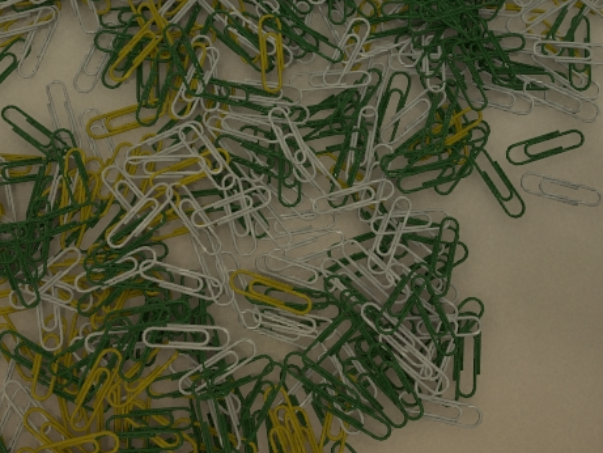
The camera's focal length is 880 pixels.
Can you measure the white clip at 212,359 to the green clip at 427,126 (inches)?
4.3
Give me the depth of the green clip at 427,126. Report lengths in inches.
12.2
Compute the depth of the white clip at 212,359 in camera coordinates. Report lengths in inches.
11.4
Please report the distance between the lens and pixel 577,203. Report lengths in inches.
12.2
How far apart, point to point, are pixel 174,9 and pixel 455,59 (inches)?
4.0
